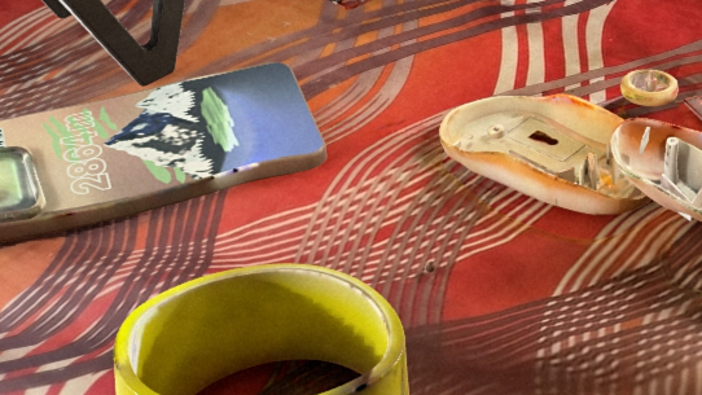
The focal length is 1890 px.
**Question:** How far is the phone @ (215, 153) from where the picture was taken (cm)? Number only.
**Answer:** 76.6

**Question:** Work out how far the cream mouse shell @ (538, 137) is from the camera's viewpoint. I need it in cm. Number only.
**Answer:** 76.8

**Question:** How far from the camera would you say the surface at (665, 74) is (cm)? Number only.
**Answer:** 78.4

